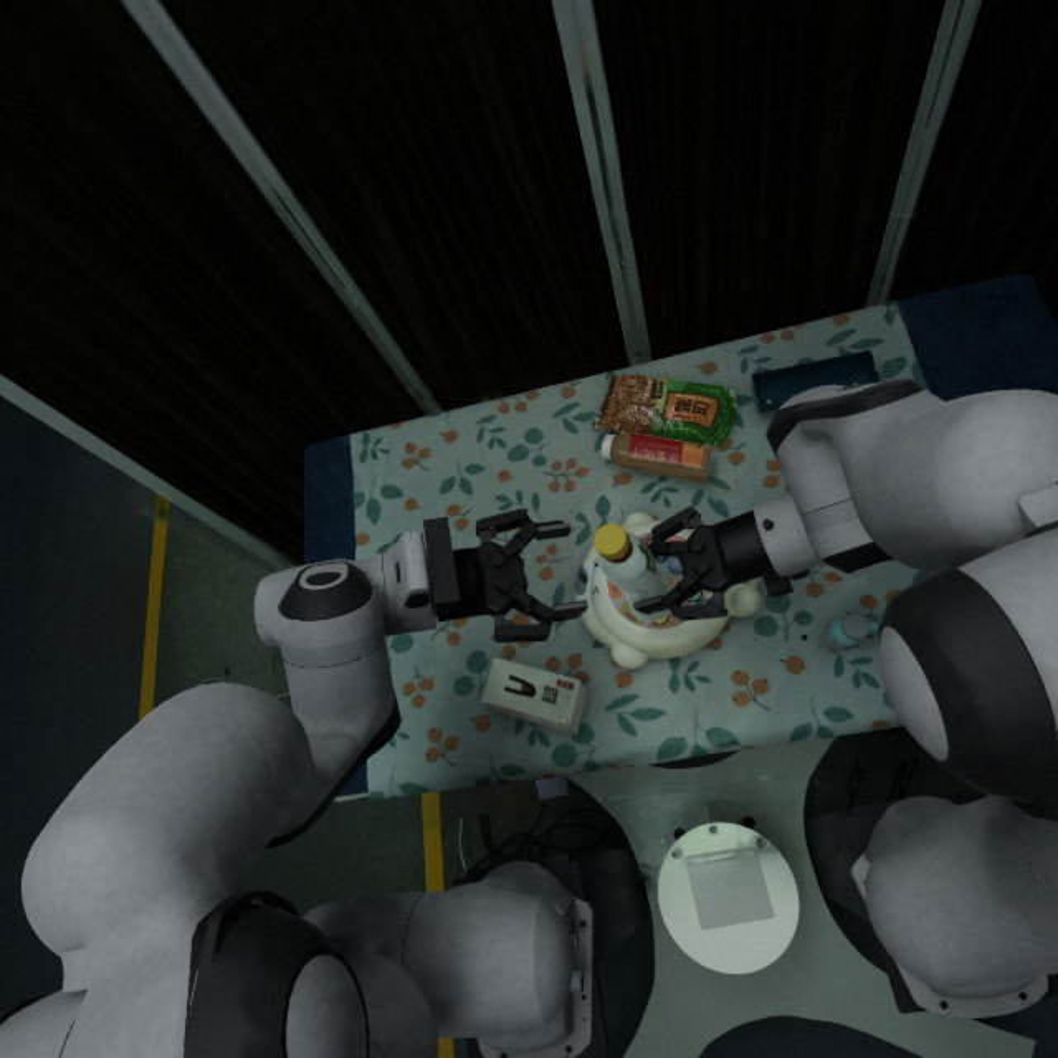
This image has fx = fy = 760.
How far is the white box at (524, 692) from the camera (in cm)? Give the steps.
Real span ≈ 13.6 cm
Endpoints: (486, 682), (583, 709)
Span in the image = √((583 − 486)² + (709 − 682)²) = 101 px
Depth = focal length × real span / span in the image = 760 × 13.6 / 101 = 102.3 cm
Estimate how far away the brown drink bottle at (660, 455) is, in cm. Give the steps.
Real span ≈ 14.8 cm
Endpoints: (611, 445), (710, 465)
Span in the image = √((710 − 611)² + (465 − 445)²) = 101 px
Depth = focal length × real span / span in the image = 760 × 14.8 / 101 = 111.4 cm
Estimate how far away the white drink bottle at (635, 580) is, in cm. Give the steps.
Real span ≈ 5.1 cm
Endpoints: (622, 591), (657, 564)
Span in the image = √((657 − 622)² + (591 − 564)²) = 44 px
Depth = focal length × real span / span in the image = 760 × 5.1 / 44 = 88.1 cm
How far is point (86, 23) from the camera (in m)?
0.922
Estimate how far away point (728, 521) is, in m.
0.865
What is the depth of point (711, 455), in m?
1.120
